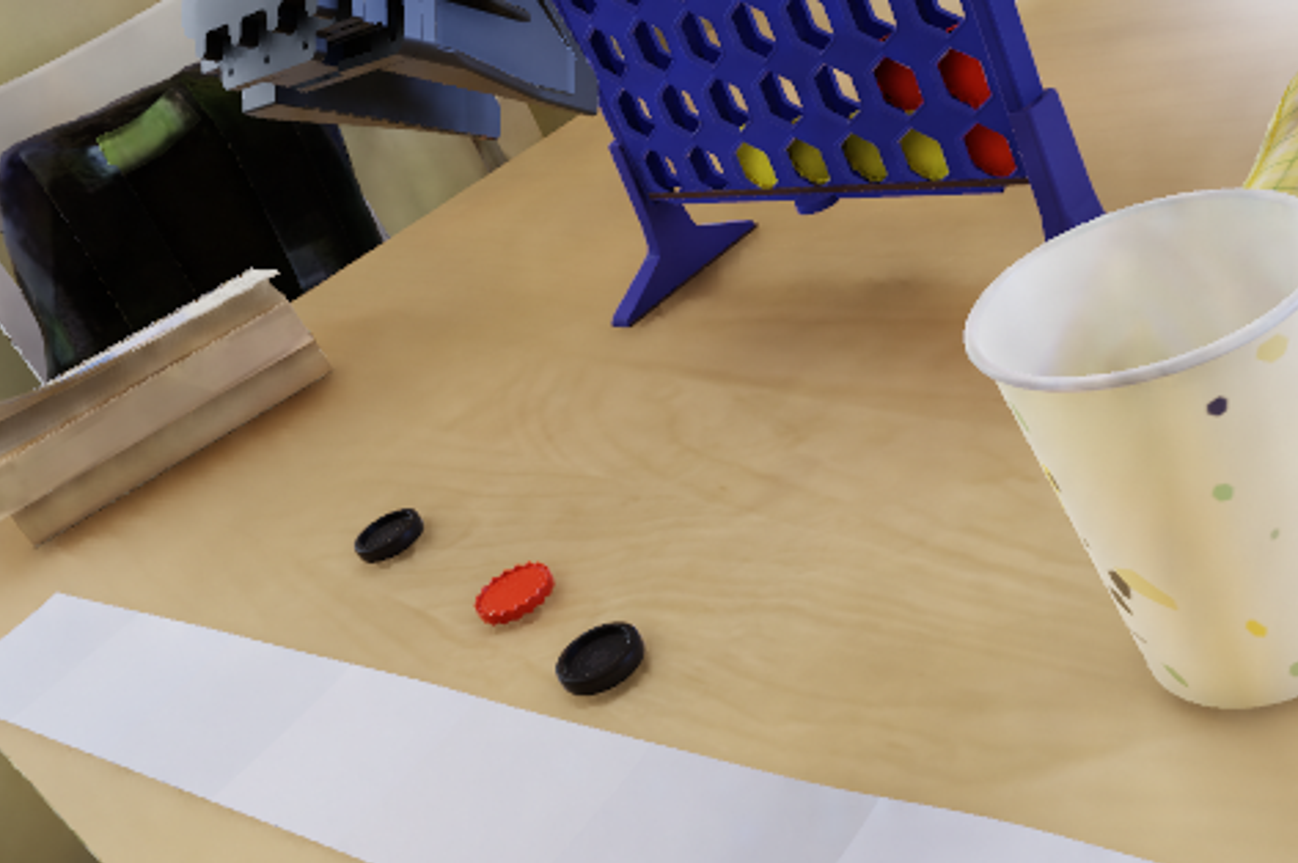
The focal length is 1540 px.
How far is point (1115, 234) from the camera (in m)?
0.405
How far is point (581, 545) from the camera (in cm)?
61.3
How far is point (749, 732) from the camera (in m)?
0.471
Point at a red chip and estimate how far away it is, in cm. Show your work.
Position in the image: (529, 592)
Opposite edges: (478, 614), (549, 572)
Span in pixels = √((549 - 478)² + (614 - 572)²) = 82 px
Physical span ≈ 3.1 cm
Distance from the camera = focal length × physical span / span in pixels = 1540 × 3.1 / 82 = 58.2 cm
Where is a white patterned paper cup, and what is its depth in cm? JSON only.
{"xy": [1197, 435], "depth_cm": 34.4}
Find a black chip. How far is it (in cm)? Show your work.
Position in the image: (584, 658)
Opposite edges: (558, 679), (642, 637)
Span in pixels = √((642 - 558)² + (679 - 637)²) = 94 px
Physical span ≈ 3.2 cm
Distance from the camera = focal length × physical span / span in pixels = 1540 × 3.2 / 94 = 52.4 cm
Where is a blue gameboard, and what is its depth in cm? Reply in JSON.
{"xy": [818, 92], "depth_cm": 65.4}
